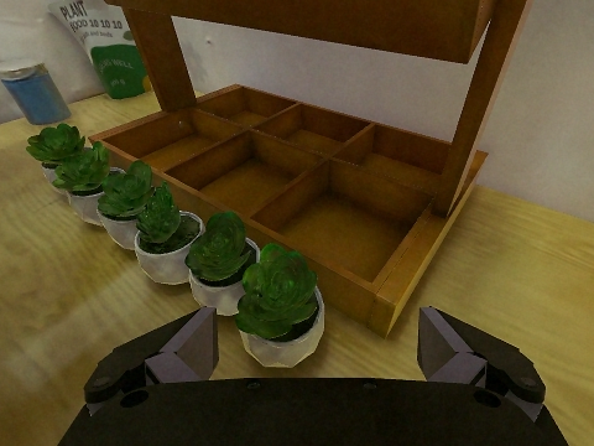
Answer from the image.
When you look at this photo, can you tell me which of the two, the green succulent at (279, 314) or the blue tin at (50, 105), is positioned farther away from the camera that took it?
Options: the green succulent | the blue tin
the blue tin
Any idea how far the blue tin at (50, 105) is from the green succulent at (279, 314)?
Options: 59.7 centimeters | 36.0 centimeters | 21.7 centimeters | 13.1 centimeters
59.7 centimeters
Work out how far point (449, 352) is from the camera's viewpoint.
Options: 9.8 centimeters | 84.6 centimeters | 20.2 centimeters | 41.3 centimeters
9.8 centimeters
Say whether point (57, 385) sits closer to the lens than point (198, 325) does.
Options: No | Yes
No
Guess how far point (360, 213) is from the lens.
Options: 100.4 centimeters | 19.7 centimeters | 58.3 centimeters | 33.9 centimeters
33.9 centimeters
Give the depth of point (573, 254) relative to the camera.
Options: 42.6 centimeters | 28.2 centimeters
28.2 centimeters
